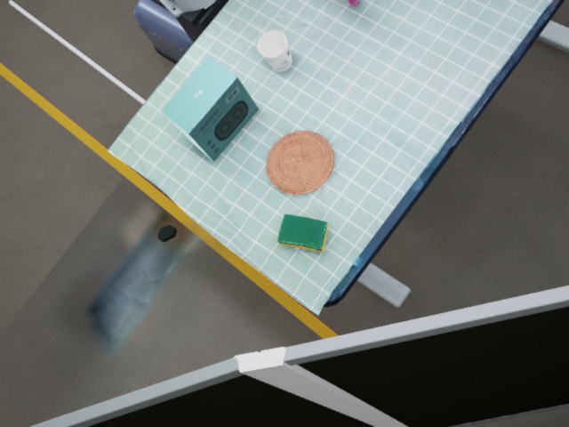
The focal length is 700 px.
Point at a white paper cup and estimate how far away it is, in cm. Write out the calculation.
Position in the image: (270, 46)
Edge pixels: (264, 34), (290, 65)
Span in the image = √((290 - 264)² + (65 - 34)²) = 40 px
Actual span ≈ 9.5 cm
Depth = focal length × actual span / span in the image = 700 × 9.5 / 40 = 166.2 cm
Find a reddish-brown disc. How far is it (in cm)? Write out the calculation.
Position in the image: (290, 171)
Edge pixels: (266, 162), (334, 162)
Span in the image = 334 - 266 = 68 px
Actual span ≈ 15.7 cm
Depth = focal length × actual span / span in the image = 700 × 15.7 / 68 = 161.6 cm
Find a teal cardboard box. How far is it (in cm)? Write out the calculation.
Position in the image: (220, 95)
Edge pixels: (186, 137), (237, 77)
Span in the image = √((237 - 186)² + (137 - 77)²) = 79 px
Actual span ≈ 17.4 cm
Depth = focal length × actual span / span in the image = 700 × 17.4 / 79 = 154.2 cm
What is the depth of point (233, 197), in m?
1.611
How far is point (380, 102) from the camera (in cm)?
159.0
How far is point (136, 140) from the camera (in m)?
1.741
